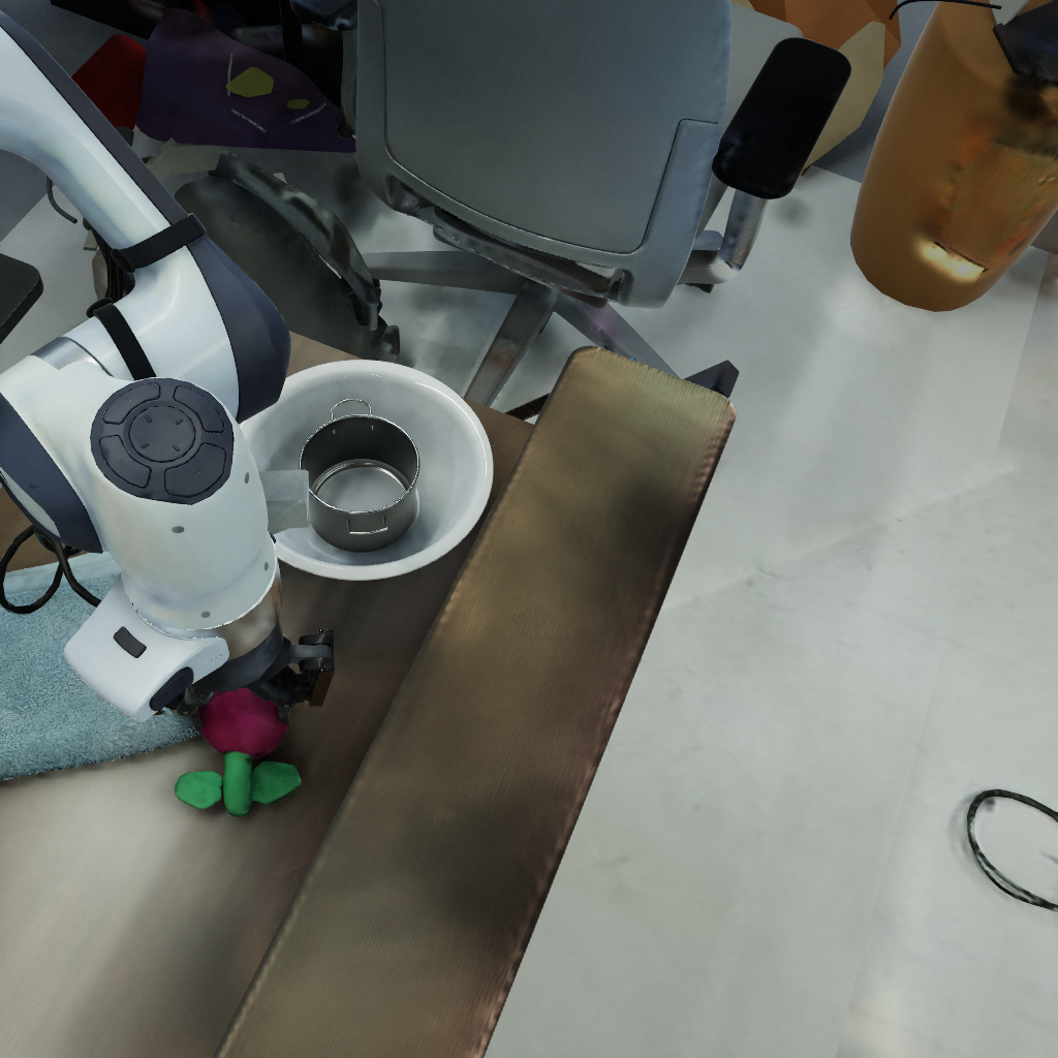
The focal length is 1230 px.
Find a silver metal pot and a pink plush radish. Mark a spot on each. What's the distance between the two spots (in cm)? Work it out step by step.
Silver metal pot: at (361, 441), depth ≈ 102.2 cm
Pink plush radish: at (247, 725), depth ≈ 88.1 cm
Difference across the image ≈ 22.3 cm
Depth difference = 102.2 - 88.1 = 14.1 cm
Straight-line distance = √(difference across the image² + depth difference²) = √(22.3² + 14.1²) = 26.4 cm
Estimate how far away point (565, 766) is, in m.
0.79
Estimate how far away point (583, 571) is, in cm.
87.0
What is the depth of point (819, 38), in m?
2.30
